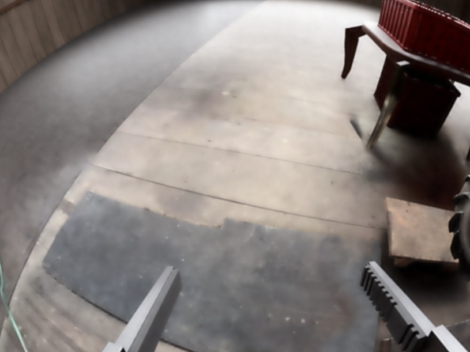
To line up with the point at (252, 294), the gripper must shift left.
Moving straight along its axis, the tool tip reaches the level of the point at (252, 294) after 33.5cm.
